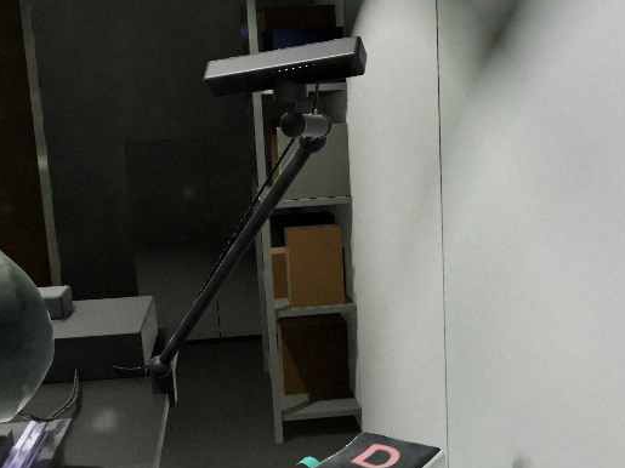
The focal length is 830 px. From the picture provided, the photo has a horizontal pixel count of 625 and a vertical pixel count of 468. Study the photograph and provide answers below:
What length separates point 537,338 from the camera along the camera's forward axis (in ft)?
4.652

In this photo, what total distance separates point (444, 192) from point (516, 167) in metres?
0.454

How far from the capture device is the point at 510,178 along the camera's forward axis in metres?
1.501

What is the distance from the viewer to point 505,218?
1.537 meters

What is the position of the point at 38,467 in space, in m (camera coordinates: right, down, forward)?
(-0.378, 0.323, 1.129)

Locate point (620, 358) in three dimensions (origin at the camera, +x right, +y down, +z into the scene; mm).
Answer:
(420, 170, 1126)

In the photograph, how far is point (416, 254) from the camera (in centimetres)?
221.6

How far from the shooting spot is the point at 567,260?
50.37 inches

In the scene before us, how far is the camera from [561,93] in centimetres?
127.0

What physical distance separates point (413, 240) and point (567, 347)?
97.1 centimetres

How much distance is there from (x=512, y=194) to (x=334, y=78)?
71.2cm

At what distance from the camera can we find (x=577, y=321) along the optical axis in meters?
1.257

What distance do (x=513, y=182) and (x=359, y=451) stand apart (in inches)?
37.35

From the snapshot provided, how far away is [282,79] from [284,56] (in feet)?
0.077

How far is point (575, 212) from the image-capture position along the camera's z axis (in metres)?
1.241

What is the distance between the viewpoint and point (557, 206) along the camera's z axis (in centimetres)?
130.4

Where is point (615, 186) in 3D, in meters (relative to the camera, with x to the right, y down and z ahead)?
(0.405, -0.063, 1.116)
